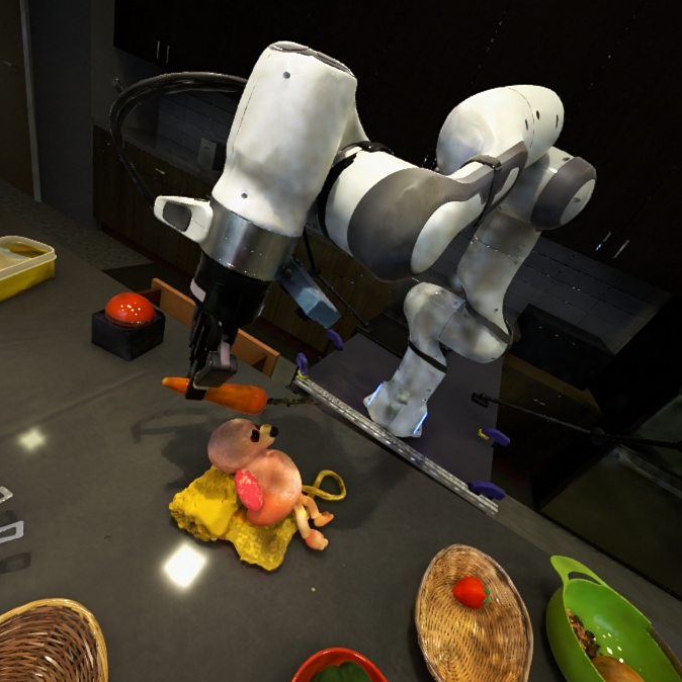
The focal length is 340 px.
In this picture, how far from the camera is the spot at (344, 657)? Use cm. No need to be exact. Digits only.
38
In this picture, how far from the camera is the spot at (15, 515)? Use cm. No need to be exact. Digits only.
40
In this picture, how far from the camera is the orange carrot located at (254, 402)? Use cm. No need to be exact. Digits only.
44
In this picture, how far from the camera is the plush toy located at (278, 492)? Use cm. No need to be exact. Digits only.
48
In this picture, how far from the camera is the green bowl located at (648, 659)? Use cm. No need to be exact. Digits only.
53
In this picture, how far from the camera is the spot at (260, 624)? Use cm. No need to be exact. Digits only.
40
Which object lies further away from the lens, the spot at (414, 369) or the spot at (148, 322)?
spot at (414, 369)
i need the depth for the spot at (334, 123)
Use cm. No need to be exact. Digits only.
28
